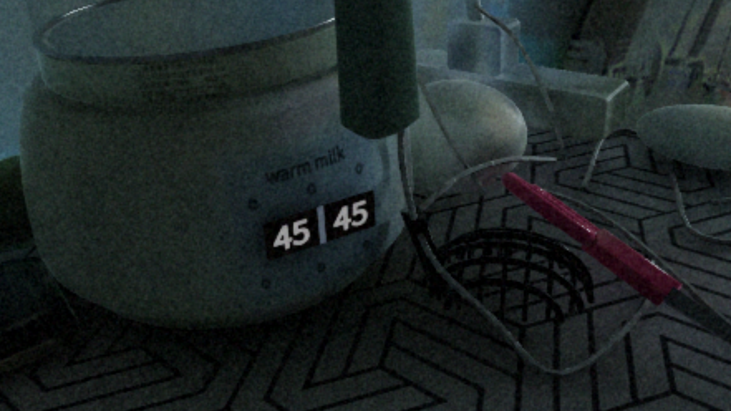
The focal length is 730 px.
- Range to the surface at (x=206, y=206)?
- roughly 26.4 centimeters
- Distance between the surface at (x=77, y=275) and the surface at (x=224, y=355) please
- roughly 6.9 centimeters
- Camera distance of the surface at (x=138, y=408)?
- roughly 26.9 centimeters
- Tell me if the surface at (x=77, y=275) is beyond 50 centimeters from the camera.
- no
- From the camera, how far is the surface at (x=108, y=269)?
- roughly 27.8 centimeters
